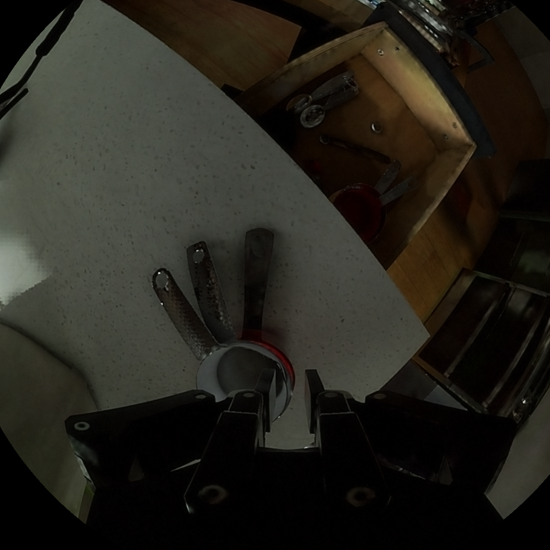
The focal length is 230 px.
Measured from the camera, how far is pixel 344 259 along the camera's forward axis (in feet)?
0.587

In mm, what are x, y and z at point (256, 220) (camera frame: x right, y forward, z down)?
(-13, 162, -39)

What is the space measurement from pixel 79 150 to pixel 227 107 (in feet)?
0.428

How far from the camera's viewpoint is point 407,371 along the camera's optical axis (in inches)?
48.11

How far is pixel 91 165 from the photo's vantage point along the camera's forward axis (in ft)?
0.427

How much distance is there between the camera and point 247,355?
15.5cm

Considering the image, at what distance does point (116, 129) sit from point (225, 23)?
1.423 m

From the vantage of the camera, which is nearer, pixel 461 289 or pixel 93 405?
pixel 93 405

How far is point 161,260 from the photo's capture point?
158 millimetres

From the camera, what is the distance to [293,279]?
0.580 ft

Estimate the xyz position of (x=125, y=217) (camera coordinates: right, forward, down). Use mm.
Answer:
(-113, 146, -40)

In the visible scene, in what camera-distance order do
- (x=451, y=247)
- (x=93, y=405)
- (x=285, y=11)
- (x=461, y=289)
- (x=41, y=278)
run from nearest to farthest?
(x=41, y=278)
(x=93, y=405)
(x=285, y=11)
(x=461, y=289)
(x=451, y=247)

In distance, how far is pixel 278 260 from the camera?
17.1 cm

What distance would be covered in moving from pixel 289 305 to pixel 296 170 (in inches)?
4.07

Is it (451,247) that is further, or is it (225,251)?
(451,247)

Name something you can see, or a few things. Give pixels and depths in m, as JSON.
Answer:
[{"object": "measuring spoons", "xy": [334, 86], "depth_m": 0.263}, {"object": "measuring cup", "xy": [251, 323], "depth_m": 0.151}]

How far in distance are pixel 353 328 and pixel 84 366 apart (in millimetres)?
271

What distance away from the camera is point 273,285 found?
17.5 centimetres
